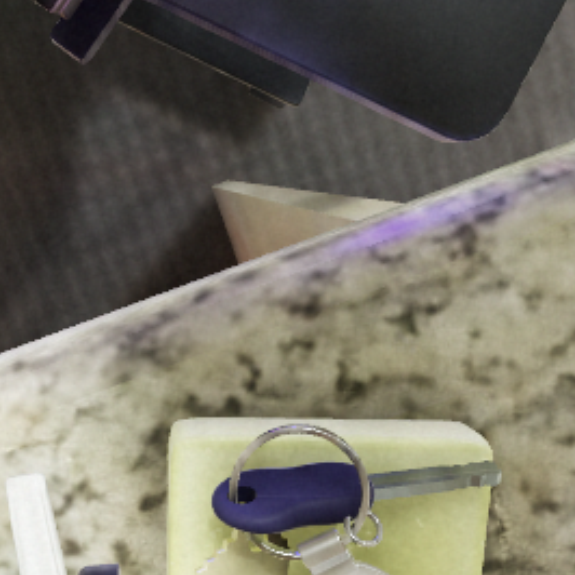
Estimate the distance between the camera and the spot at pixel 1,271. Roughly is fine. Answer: I'd estimate 115 cm.
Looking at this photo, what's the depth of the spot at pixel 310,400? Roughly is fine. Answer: Maybe 22 cm.
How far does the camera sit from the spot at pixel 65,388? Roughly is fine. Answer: Somewhere near 21 cm.
